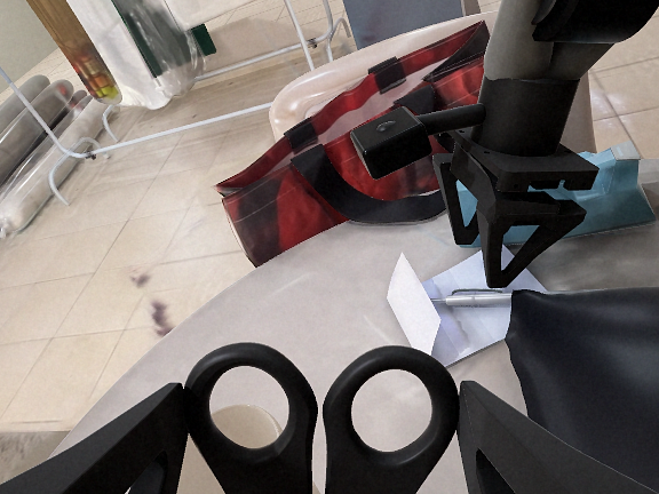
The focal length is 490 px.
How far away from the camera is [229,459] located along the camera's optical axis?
0.366ft

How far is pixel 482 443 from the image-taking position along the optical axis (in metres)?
0.094

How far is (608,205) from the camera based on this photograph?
40.6cm

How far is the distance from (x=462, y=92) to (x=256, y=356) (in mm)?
492

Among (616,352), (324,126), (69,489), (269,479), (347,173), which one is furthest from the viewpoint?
(324,126)

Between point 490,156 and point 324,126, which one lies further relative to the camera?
point 324,126

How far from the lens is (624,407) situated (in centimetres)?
26.4

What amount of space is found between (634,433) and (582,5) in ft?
0.708

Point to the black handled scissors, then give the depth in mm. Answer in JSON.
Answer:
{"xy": [284, 457], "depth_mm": 111}

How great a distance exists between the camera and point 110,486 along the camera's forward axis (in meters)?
0.075

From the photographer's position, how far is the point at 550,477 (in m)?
0.068

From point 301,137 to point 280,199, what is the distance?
106mm

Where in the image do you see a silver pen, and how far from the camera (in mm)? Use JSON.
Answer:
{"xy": [477, 300], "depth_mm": 398}

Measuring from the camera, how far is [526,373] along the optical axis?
31.5 centimetres

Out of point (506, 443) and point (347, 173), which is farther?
point (347, 173)

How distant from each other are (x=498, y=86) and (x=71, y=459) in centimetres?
29.9

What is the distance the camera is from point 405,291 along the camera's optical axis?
0.403 metres

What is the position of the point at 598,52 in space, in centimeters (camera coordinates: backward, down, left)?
(-28.3, -11.2, -15.5)

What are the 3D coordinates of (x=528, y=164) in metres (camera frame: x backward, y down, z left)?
(-0.300, -0.051, -0.121)
